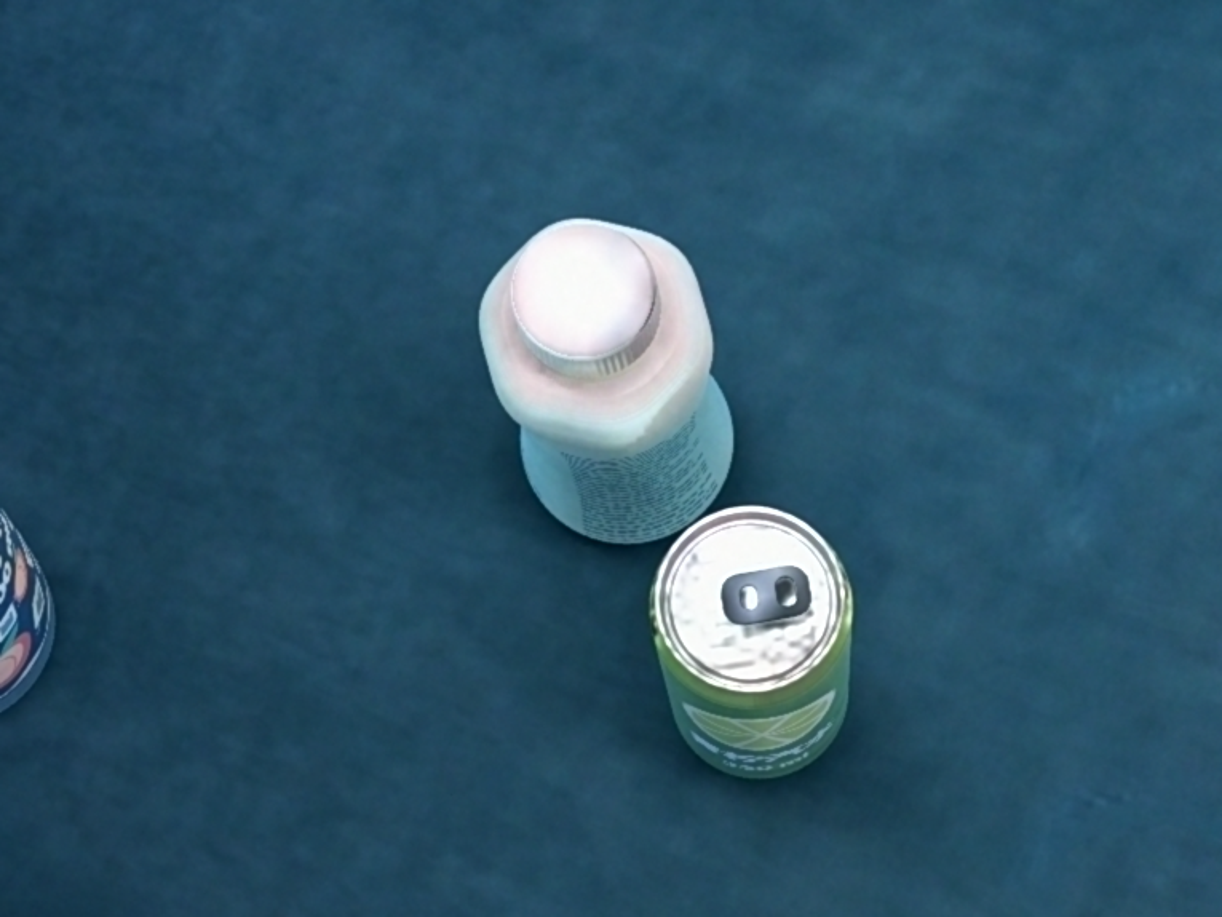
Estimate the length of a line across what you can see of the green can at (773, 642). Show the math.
Physical span ≈ 5.4 cm
Endpoints: (654, 642), (851, 642)
Apparent span = 851 - 654 = 197 px
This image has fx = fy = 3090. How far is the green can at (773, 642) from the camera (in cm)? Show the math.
Distance = focal length * physical span / apparent span = 3090 * 5.4 / 197 = 84.7 cm
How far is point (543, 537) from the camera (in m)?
0.998
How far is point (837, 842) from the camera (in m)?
0.982
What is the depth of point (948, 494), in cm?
100.9
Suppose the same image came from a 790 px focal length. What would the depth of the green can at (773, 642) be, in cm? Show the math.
Distance = focal length * physical span / apparent span = 790 * 5.4 / 197 = 21.7 cm
